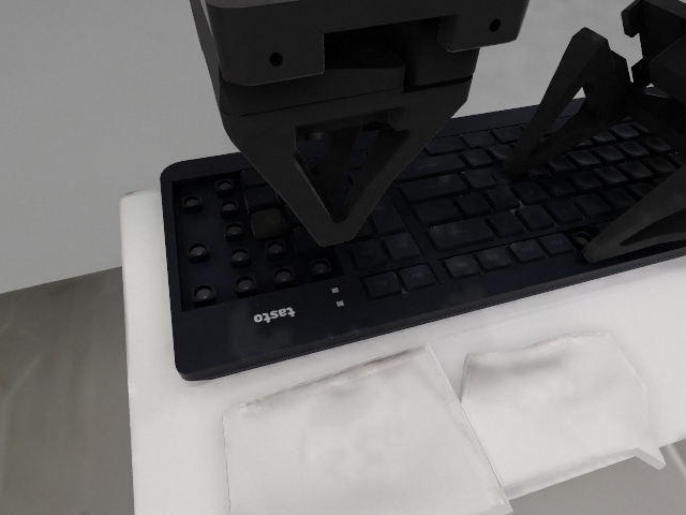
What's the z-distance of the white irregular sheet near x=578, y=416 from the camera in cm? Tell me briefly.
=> It's roughly 17.5 cm from the lens.
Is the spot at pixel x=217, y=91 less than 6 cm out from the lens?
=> no
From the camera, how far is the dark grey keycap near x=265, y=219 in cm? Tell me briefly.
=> It's roughly 23.1 cm from the lens.
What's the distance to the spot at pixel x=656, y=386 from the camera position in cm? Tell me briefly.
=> That's 19.2 cm.
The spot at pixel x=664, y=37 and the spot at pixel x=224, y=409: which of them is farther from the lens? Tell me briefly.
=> the spot at pixel x=664, y=37
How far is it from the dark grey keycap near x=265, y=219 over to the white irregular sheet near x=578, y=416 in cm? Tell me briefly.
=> ~17.2 cm
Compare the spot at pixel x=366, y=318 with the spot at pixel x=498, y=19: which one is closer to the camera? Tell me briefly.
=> The spot at pixel x=498, y=19.
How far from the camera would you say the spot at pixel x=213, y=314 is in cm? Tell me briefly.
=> The spot at pixel x=213, y=314 sits about 19.1 cm away.
